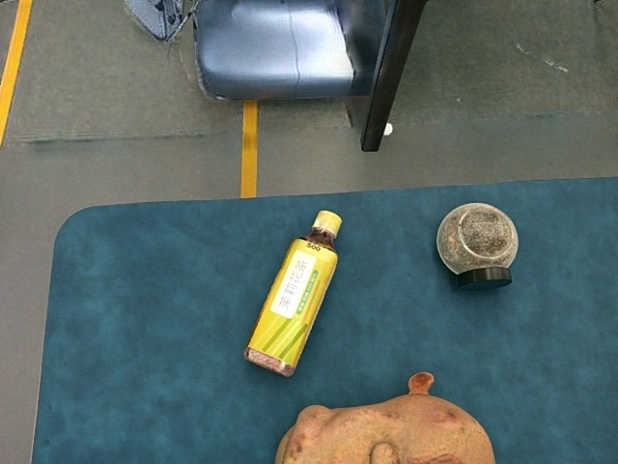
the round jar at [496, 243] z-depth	0.566 m
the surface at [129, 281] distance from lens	0.613 m
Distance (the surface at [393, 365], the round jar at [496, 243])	0.193 m
